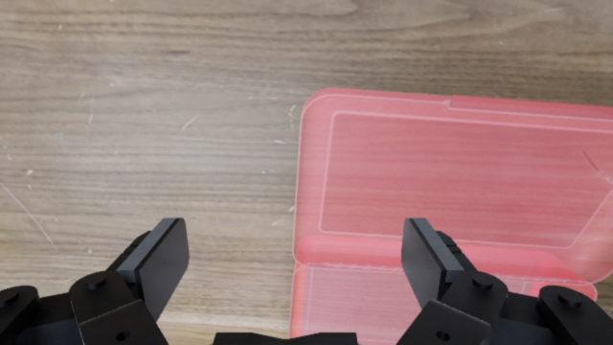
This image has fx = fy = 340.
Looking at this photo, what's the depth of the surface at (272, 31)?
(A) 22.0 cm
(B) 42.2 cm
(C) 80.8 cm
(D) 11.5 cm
A
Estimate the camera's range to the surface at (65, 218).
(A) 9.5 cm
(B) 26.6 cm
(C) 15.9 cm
B
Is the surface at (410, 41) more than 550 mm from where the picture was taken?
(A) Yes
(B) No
B
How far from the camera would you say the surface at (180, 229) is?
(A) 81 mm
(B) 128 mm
B
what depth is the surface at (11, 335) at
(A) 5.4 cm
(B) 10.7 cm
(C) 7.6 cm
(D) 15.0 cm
C
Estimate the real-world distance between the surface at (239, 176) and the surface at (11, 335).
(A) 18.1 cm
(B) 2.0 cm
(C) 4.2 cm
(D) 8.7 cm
A
